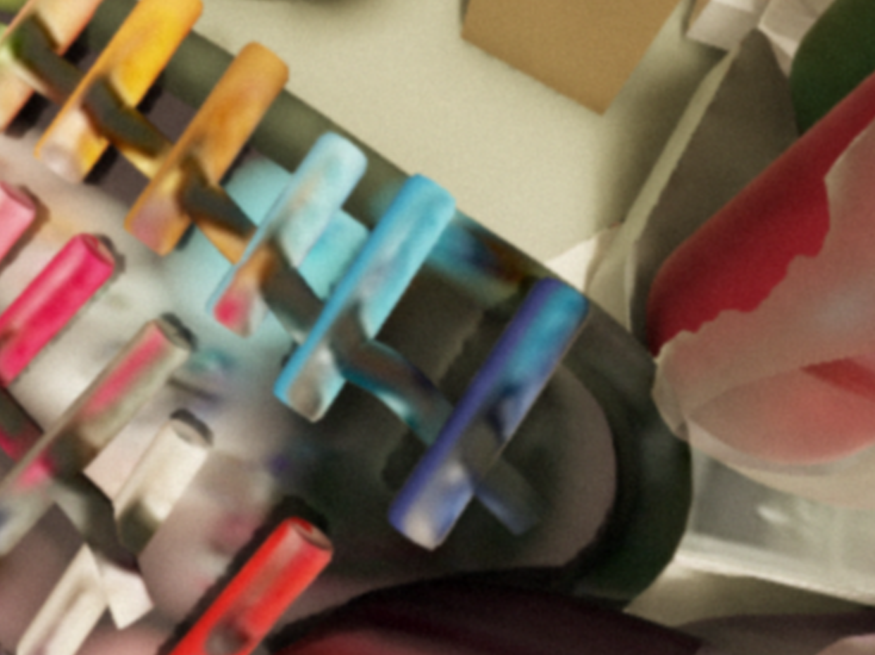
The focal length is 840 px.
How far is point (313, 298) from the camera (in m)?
0.152
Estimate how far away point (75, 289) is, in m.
0.163
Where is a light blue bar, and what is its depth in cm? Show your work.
Location: (303, 384)
Edges: (293, 407), (438, 183)
Apparent span = sqrt((438 - 293)**2 + (407 - 183)**2) = 267 px
Real span ~ 4.7 cm
Distance = focal length * real span / apparent span = 840 * 4.7 / 267 = 14.8 cm
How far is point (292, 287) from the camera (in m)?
0.152
